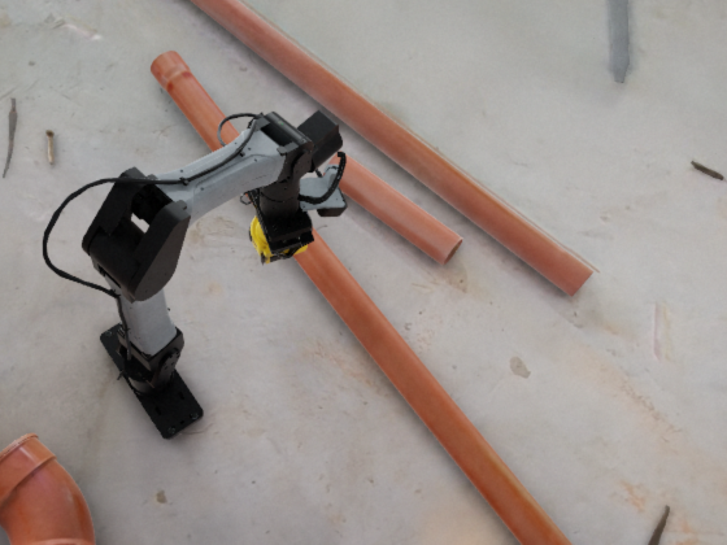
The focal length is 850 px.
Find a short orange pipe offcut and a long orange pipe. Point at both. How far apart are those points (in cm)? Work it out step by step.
Short orange pipe offcut: pixel (386, 197), depth: about 143.7 cm
Long orange pipe: pixel (386, 138), depth: about 149.9 cm
Gap in the image plane: about 10.8 cm
Depth gap = 149.9 - 143.7 = 6.2 cm
Distance = sqrt(gap in the image plane^2 + depth gap^2) = sqrt(10.8^2 + 6.2^2) = 12.5 cm
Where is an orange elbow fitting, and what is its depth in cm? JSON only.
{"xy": [17, 489], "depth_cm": 112.6}
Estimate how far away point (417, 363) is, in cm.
130.7
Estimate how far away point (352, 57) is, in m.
1.641
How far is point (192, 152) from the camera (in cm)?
151.6
